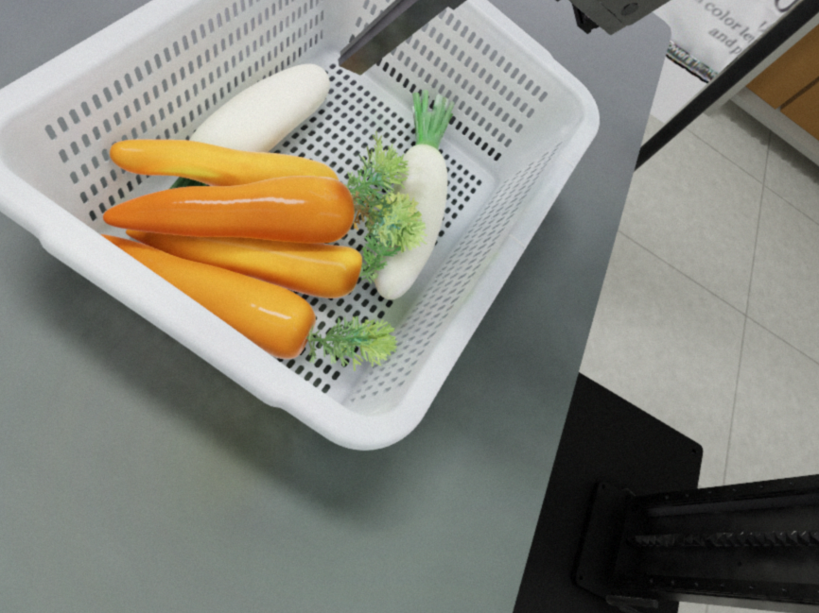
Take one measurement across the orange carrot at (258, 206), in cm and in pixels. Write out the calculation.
True size ≈ 17.1 cm
Opposite edges: (139, 197), (419, 219)
Size in pixels = √((419 − 139)² + (219 − 197)²) = 281 px
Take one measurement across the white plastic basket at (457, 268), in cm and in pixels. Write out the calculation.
True size ≈ 25.5 cm
Opposite edges: (121, 18), (503, 284)
Size in pixels = √((503 − 121)² + (284 − 18)²) = 465 px
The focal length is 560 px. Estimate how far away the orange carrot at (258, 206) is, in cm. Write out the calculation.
Distance from the camera = focal length × true size ÷ size in pixels = 560 × 17.1 ÷ 281 = 34.1 cm
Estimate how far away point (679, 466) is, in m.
1.013
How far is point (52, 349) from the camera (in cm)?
33.0
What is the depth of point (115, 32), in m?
0.297
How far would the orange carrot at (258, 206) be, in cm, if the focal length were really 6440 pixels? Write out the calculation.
Distance from the camera = focal length × true size ÷ size in pixels = 6440 × 17.1 ÷ 281 = 391.9 cm
